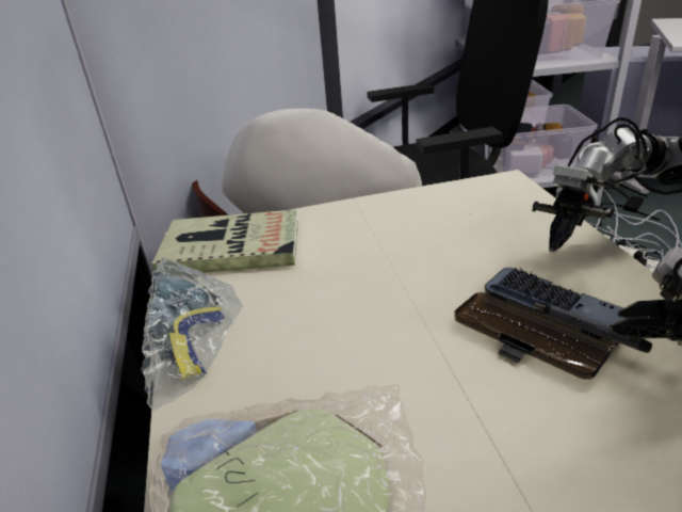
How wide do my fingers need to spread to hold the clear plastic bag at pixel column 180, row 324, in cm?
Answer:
Approx. 11.0 centimetres.
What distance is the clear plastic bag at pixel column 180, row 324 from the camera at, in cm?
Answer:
Approx. 76.2 centimetres.
